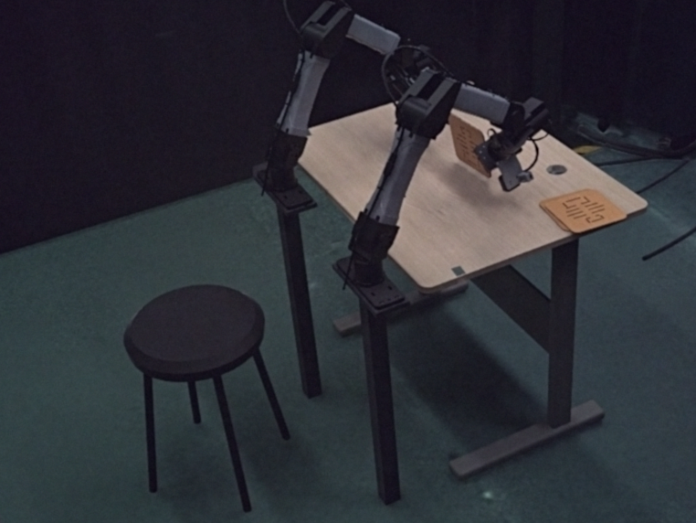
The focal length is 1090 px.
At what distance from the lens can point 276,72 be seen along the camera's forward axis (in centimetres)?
388.6

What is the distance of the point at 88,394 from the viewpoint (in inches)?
123.42

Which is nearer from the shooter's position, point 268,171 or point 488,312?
point 268,171

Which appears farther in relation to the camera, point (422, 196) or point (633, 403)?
point (633, 403)

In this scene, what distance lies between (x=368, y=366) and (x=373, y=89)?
6.007 feet

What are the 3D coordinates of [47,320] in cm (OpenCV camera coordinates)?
(-95.3, 18.7, 345.2)

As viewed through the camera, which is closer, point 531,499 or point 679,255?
point 531,499

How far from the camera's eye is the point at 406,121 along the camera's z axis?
2.21 metres

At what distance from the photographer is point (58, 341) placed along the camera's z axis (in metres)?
3.36

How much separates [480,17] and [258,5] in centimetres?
88.3

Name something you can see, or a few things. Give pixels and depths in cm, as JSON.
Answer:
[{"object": "orange brown wooden slotted board", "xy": [582, 209], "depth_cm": 248.4}]

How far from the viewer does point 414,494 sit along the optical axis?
8.912 feet

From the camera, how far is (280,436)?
2926 mm

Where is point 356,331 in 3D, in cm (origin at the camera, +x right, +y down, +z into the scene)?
(2.6, 21.0, 327.9)

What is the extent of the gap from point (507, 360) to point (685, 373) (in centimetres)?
48.8

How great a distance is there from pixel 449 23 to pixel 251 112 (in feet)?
2.60

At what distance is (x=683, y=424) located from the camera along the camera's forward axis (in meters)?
2.84

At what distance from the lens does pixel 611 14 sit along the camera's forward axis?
152.41 inches
